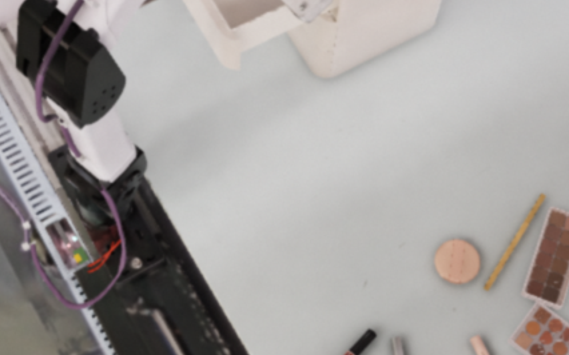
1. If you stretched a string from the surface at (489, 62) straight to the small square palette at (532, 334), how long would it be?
0.38 m
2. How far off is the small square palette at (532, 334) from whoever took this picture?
1.55 m
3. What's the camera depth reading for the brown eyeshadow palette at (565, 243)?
1.60 m
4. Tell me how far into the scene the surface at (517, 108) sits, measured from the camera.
1.68 m
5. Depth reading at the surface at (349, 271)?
1.58 m
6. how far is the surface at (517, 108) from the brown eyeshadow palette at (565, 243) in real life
0.20 m
